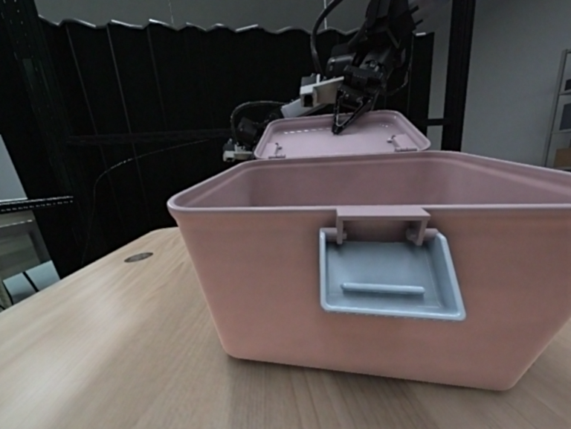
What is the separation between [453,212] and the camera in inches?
2.87

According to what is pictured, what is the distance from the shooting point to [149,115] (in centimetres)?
130.7

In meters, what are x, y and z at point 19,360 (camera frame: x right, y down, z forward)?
(-0.237, 0.130, 0.171)

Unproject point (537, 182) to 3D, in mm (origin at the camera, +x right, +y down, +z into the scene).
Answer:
(149, -19, 113)

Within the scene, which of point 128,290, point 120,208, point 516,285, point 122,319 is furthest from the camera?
point 120,208

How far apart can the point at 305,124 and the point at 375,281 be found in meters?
0.34

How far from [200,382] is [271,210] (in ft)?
0.48

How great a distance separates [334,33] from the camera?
1.40m

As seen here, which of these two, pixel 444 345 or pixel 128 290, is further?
pixel 128 290

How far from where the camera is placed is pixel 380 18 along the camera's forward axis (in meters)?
0.32

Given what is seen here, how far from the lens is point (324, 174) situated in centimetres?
22.4

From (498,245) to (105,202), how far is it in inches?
76.83

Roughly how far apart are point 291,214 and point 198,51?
1711 mm

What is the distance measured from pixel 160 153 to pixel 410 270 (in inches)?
64.85

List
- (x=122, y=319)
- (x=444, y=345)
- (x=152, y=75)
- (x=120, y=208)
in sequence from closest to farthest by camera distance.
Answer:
1. (x=444, y=345)
2. (x=122, y=319)
3. (x=152, y=75)
4. (x=120, y=208)

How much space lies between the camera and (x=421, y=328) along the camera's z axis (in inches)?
4.07

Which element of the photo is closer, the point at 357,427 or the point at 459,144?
the point at 357,427

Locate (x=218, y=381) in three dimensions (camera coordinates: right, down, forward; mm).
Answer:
(-48, 120, 138)

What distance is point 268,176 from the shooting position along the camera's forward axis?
0.23 m

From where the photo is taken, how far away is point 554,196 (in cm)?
10.5

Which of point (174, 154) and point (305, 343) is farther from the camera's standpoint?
point (174, 154)

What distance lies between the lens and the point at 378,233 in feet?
0.27

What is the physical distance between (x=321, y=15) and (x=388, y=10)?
0.11 metres
